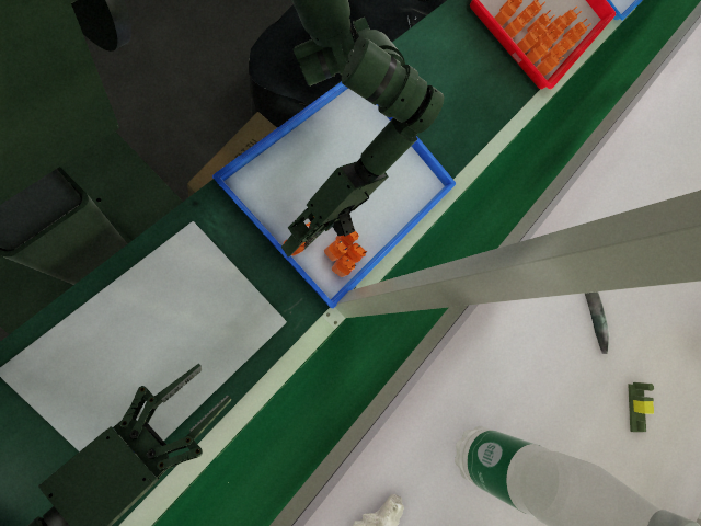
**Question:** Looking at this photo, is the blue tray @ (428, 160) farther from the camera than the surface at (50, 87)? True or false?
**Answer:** True

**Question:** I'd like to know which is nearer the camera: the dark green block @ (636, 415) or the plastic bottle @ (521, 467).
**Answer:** The plastic bottle

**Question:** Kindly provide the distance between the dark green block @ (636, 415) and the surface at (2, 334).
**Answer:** About 64.1 inches

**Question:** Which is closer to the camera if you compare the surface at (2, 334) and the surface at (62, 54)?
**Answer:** The surface at (62, 54)

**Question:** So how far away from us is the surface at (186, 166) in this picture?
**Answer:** About 61.1 inches

